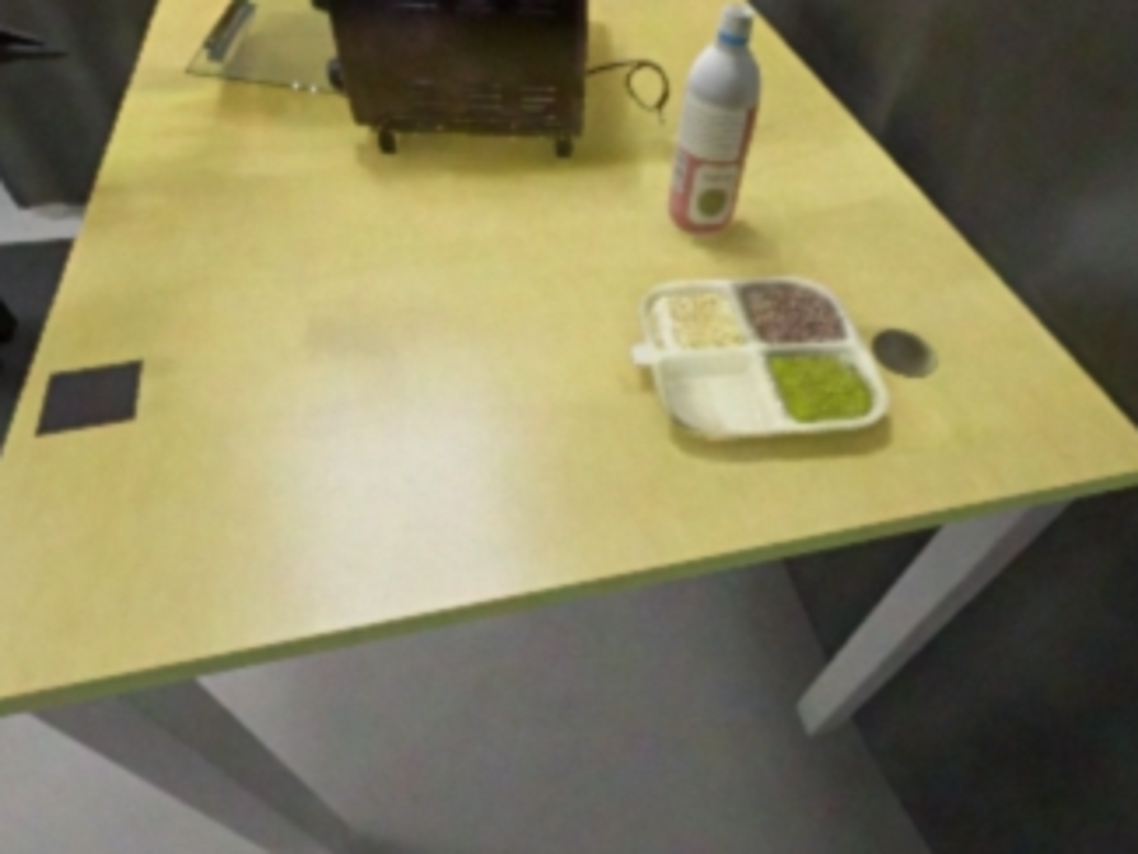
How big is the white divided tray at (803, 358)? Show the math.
True size ≈ 19.2 cm
Edges: (630, 363), (868, 354)
Size in the image = √((868 - 630)² + (363 - 354)²) = 238 px
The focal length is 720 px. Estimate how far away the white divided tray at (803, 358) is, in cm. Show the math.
Distance from the camera = focal length · true size / size in the image = 720 · 19.2 / 238 = 58.1 cm
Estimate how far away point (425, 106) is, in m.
0.697
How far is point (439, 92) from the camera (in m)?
0.686
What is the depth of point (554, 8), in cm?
63.9
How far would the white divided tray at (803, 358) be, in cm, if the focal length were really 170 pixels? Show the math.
Distance from the camera = focal length · true size / size in the image = 170 · 19.2 / 238 = 13.7 cm
